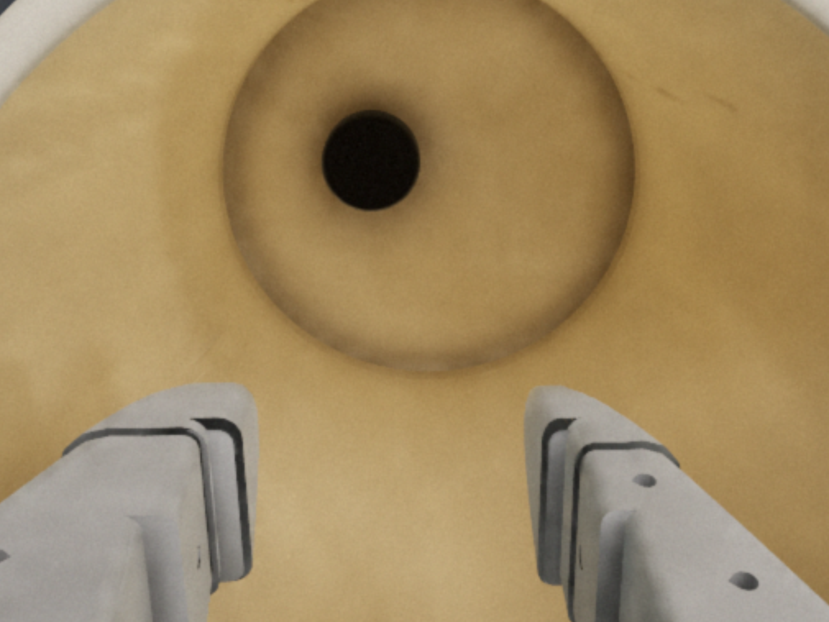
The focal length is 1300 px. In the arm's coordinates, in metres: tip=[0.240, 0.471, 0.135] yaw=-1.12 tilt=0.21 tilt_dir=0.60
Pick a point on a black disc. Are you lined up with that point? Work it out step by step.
Black disc: at (353, 156)
Where the gripper would land: (350, 169)
Offset right in the picture ≈ 0.001 m
Offset up in the picture ≈ 0.002 m
Picture right, in the arm's axes = (cos(yaw), sin(yaw)) = (cos(-1.12), sin(-1.12)) = (0.436, -0.900)
Picture up, in the arm's axes = (-sin(yaw), cos(yaw)) = (0.900, 0.436)
Move = offset right * picture right + offset up * picture up = 0.001 * (0.436, -0.900) + 0.002 * (0.900, 0.436) = (0.002, 0.000) m
New position = tip + move = (0.240, 0.471) + (0.002, 0.000) = (0.242, 0.471) m
Length of the move = sqrt(0.002^2 + 0.000^2) = 0.002 m
Lined up (within 0.02 m)? 0.002 < 0.02, so yes
